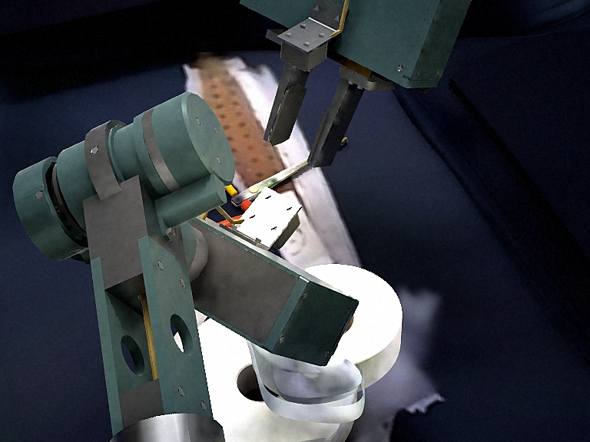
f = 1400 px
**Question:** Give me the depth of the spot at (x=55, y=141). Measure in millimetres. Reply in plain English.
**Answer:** Depth: 1167 millimetres.

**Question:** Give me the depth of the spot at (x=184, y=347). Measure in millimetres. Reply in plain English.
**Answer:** Depth: 592 millimetres.

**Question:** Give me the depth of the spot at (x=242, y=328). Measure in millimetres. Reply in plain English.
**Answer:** Depth: 742 millimetres.

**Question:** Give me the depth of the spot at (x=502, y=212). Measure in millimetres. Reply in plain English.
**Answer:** Depth: 1080 millimetres.

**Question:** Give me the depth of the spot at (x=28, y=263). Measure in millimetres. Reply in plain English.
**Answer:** Depth: 1071 millimetres.

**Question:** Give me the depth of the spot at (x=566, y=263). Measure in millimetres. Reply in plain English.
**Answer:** Depth: 1037 millimetres.

